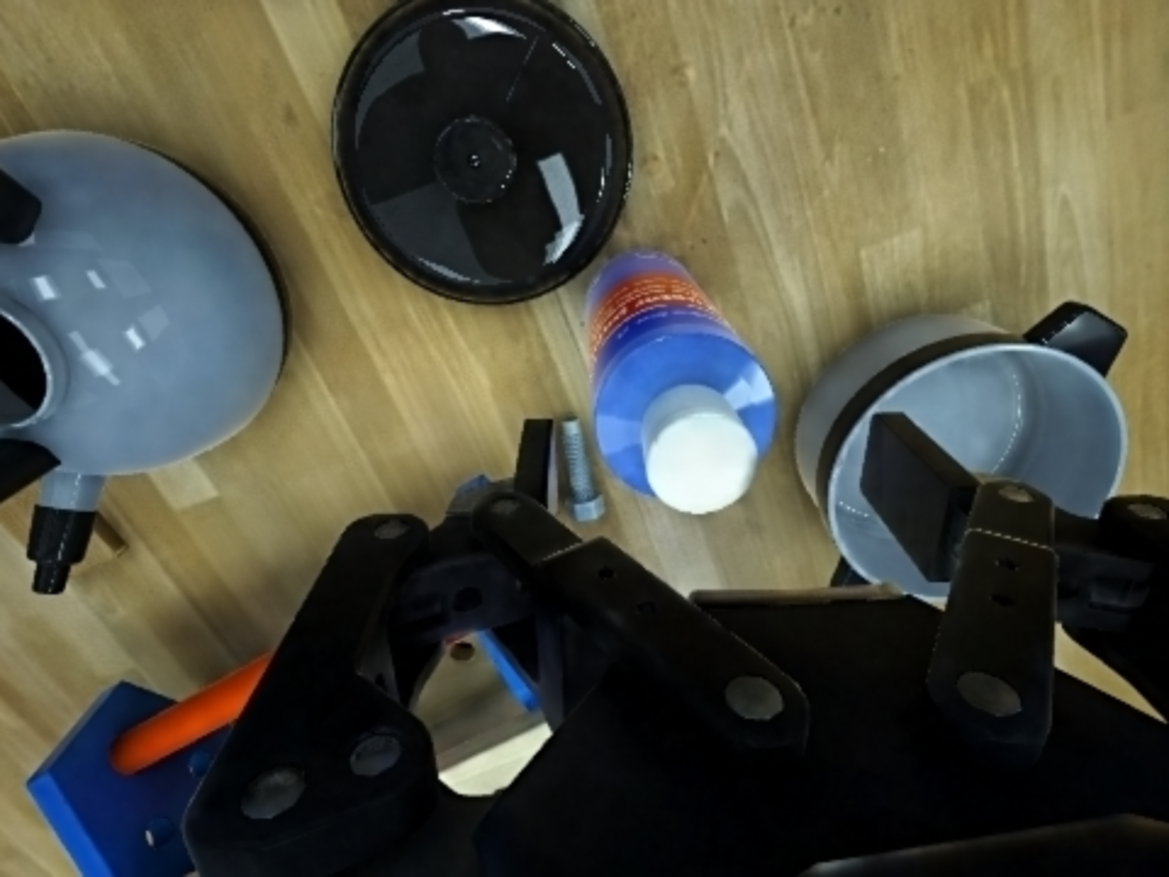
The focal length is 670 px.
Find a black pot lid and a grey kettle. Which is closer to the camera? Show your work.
Black pot lid: at (505, 130), depth ≈ 26.3 cm
Grey kettle: at (84, 378), depth ≈ 23.1 cm
Comparison: 23.1 < 26.3
Closer to the camera: grey kettle
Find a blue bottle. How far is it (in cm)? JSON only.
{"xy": [639, 288], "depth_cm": 23.0}
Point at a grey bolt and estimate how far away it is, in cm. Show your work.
Position in the image: (580, 481)
Endpoints: (581, 429), (585, 521)
Apparent size = √((585 − 581)² + (521 − 429)²) = 92 px
Actual size ≈ 4.7 cm
Distance from the camera = focal length × actual size ÷ apparent size = 670 × 4.7 ÷ 92 = 34.2 cm
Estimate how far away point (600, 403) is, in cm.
18.3
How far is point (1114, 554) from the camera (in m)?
0.110
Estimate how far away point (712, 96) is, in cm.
27.6
